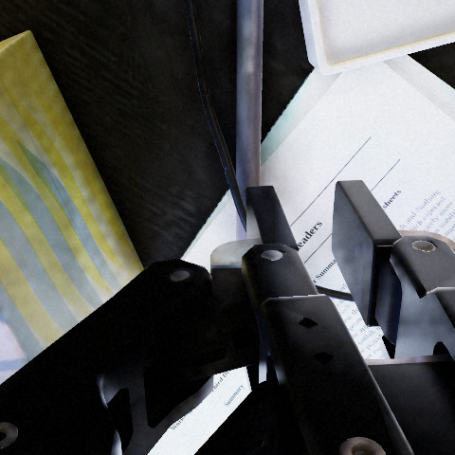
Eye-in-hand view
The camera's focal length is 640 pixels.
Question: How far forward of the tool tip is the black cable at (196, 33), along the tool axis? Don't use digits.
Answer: Seventy-nine millimetres.

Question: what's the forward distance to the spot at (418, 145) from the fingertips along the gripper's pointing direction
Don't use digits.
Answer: Eighty-one millimetres.

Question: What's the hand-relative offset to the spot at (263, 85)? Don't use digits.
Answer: Zero millimetres left / sixteen millimetres up / eighty-four millimetres forward.

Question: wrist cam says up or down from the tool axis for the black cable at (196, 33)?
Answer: Up.

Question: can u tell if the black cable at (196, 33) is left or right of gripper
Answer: Left.

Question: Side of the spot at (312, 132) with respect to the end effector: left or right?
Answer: Right.

